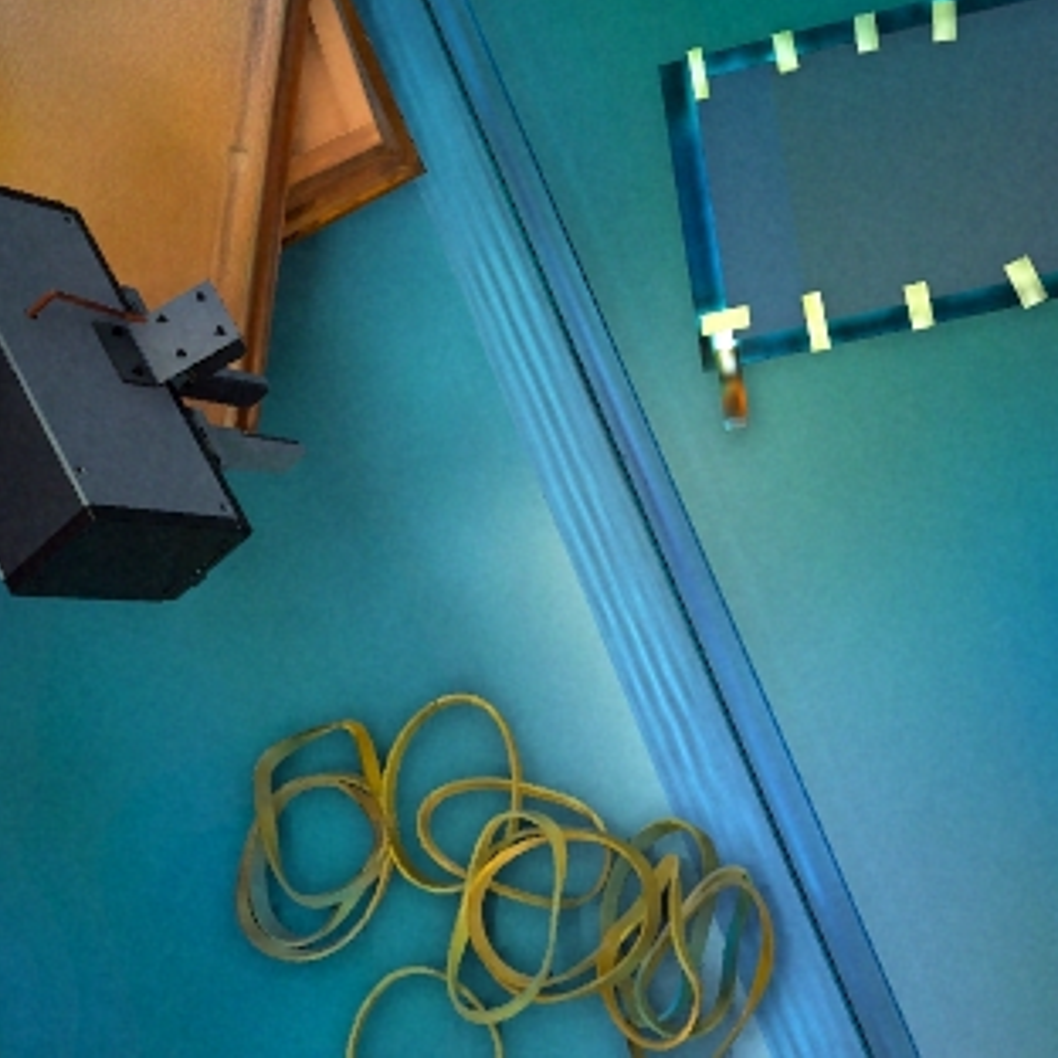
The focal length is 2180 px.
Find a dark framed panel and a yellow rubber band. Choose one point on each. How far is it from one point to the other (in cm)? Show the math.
Dark framed panel: pixel (808, 157), depth ≈ 94.6 cm
Yellow rubber band: pixel (452, 954), depth ≈ 89.0 cm
Difference across the image ≈ 36.4 cm
Depth difference = 94.6 − 89.0 = 5.6 cm
Total distance = √(difference across the image² + depth difference²) = √(36.4² + 5.6²) = 36.8 cm
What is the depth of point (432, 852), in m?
0.91
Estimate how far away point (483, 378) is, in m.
0.96
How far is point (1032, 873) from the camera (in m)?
0.86
